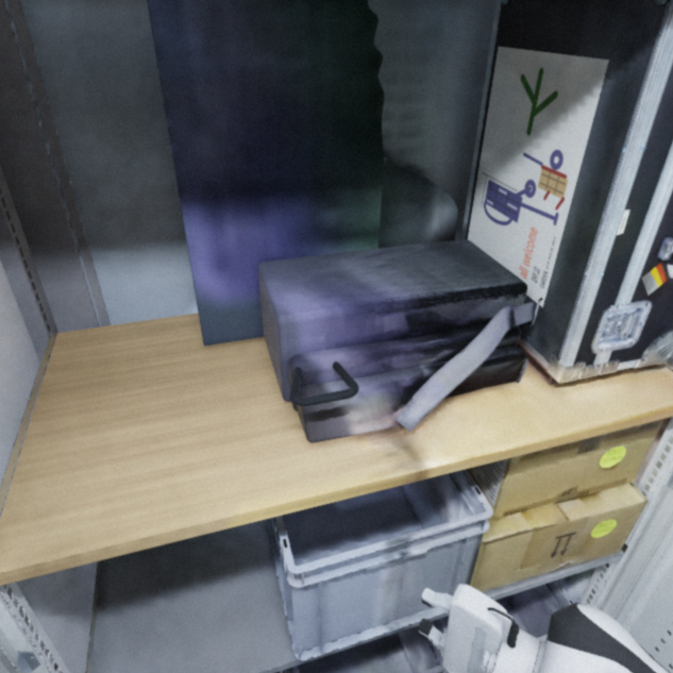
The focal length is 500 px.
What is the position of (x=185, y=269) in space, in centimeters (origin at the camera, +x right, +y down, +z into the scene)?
(-35.0, -15.6, 115.1)

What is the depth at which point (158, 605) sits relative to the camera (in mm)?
1121

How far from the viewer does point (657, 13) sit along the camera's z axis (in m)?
0.634

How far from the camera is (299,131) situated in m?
0.887

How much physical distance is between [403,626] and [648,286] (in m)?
0.832

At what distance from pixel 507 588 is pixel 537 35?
1143mm

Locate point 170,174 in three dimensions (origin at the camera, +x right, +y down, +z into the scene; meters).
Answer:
(-0.346, -0.338, 1.028)

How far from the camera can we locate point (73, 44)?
86.3cm

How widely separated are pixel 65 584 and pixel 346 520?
0.638m

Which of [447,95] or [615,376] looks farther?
[447,95]

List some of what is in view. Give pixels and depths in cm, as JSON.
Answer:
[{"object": "cardboard box", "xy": [523, 547], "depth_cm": 108.7}, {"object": "black holdall", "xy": [400, 342], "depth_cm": 90.3}]

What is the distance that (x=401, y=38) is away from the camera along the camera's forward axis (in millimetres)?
1013

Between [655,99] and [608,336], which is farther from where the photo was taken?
[608,336]

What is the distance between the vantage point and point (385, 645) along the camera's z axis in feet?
5.468

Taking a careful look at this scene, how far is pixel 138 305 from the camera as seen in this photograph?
1.166 m

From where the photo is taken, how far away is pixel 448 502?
1.100 metres

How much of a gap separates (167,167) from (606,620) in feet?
3.445

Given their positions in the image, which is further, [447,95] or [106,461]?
[447,95]
